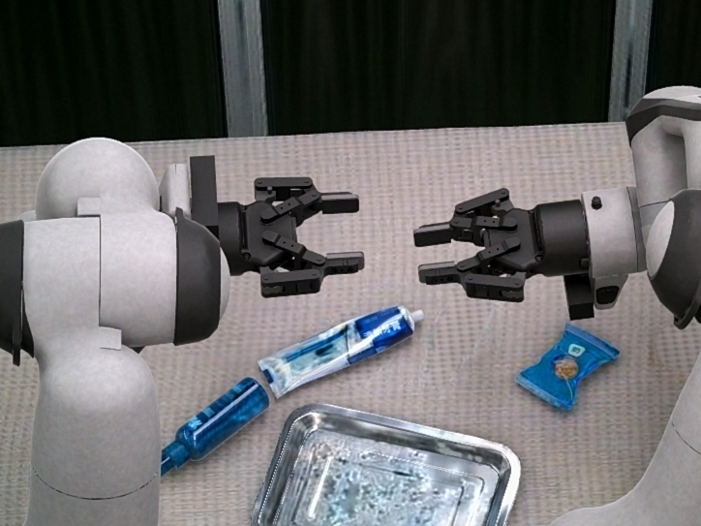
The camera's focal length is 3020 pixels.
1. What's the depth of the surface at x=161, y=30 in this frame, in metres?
3.78
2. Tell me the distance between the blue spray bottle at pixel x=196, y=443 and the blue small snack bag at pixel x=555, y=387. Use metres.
0.39
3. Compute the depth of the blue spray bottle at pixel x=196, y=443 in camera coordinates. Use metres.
3.17
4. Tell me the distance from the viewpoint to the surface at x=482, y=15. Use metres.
3.82
